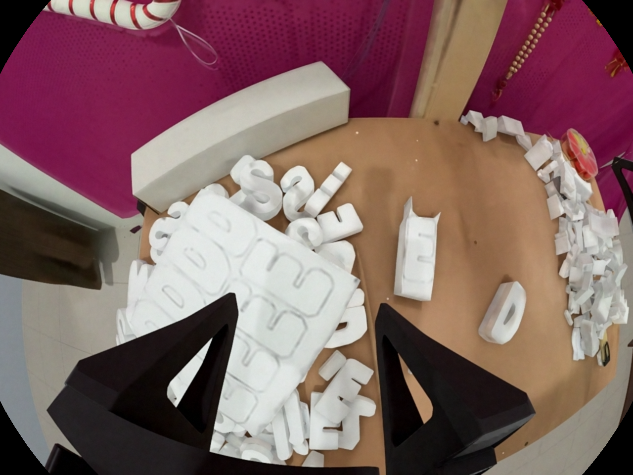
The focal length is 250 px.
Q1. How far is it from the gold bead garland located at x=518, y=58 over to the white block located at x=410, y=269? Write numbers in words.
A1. seventeen inches

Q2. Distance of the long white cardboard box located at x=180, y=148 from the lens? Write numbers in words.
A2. nine inches

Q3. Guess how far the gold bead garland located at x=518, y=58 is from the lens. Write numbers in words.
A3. ten inches

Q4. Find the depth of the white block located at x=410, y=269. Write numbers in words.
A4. eight inches

